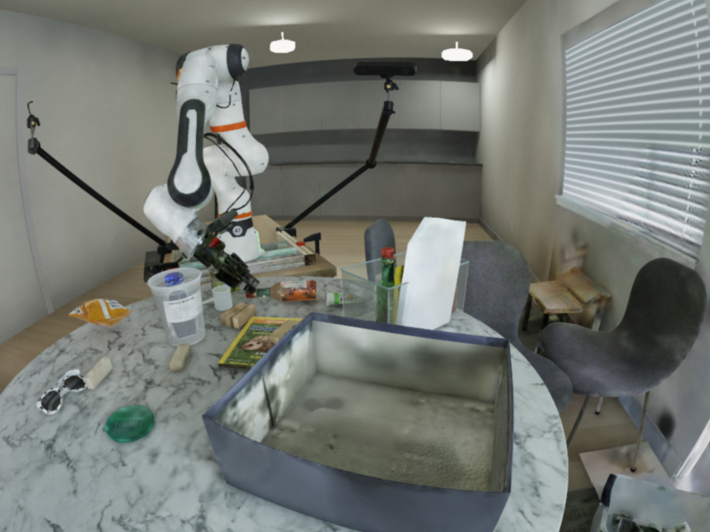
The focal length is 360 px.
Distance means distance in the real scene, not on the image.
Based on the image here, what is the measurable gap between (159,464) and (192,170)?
575 mm

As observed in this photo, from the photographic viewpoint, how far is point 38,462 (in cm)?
33.2

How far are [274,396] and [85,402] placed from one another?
35.9cm

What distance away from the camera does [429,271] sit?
67.6 centimetres

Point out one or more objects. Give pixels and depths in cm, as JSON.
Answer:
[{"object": "chair", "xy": [673, 314], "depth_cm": 91.1}, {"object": "green disc", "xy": [133, 425], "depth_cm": 44.3}, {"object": "wooden block", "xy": [98, 372], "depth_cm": 53.5}, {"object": "dark blue box", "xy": [421, 471], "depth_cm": 39.4}, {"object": "snack packet", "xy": [99, 316], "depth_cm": 65.5}, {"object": "red sauce bottle", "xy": [303, 287], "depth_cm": 87.6}]

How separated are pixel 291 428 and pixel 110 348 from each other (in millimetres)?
479

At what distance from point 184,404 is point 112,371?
8.13 inches

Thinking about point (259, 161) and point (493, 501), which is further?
point (259, 161)

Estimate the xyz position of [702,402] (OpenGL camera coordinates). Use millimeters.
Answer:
(1252, -502, -818)

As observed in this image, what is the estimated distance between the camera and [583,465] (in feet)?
3.56

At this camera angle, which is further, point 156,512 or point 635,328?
point 635,328

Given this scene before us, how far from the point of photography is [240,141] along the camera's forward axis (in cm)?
103.1

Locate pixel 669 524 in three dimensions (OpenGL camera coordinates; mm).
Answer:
(1062, -889, -672)

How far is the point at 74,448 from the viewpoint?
0.38 meters

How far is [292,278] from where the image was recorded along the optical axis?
41.51 inches

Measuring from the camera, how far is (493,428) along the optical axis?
0.45 metres

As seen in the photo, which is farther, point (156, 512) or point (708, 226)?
point (708, 226)

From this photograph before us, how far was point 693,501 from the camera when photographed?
0.62 metres
